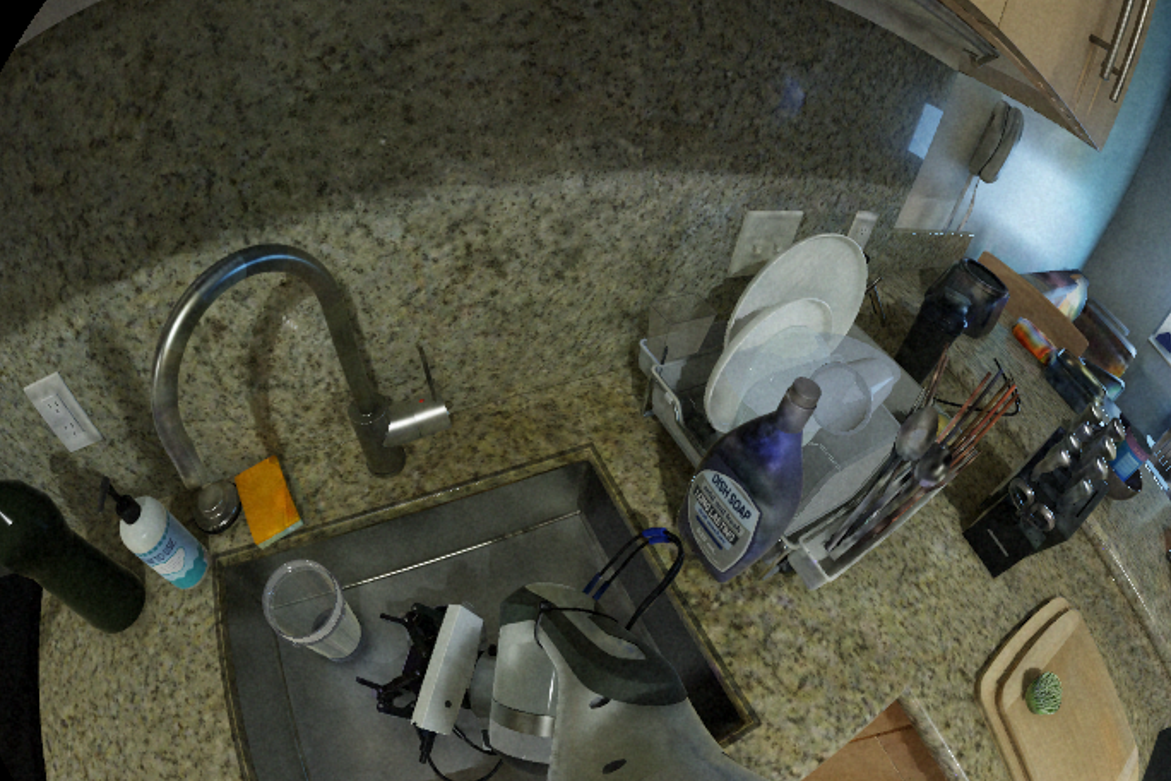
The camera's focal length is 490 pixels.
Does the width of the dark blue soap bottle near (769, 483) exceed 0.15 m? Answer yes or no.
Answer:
No
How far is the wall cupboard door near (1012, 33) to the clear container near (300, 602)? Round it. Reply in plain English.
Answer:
Around 0.91 m, point to point.
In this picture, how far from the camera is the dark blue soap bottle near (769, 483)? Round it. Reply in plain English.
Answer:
Estimated at 0.40 m.
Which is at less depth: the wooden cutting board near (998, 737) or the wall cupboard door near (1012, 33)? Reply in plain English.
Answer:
The wall cupboard door, I think.
